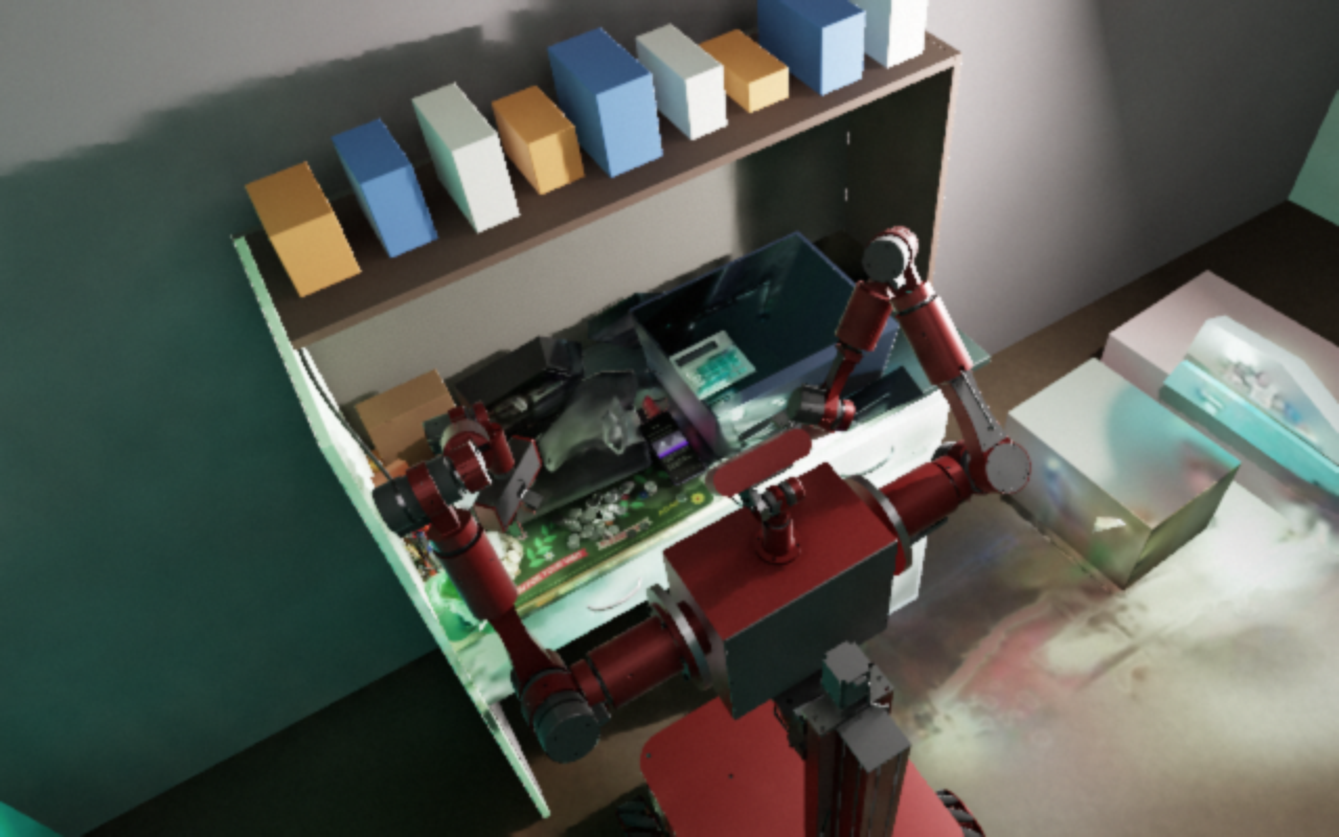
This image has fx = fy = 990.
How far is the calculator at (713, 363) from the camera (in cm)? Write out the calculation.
Physical size ≈ 13.1 cm
Edge pixels: (684, 378), (740, 350)
Size in the image = √((740 - 684)² + (378 - 350)²) = 63 px
Depth = focal length × physical size / size in the image = 990 × 13.1 / 63 = 205.9 cm
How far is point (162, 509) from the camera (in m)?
2.109
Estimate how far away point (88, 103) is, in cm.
153.6
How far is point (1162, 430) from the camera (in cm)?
277.6
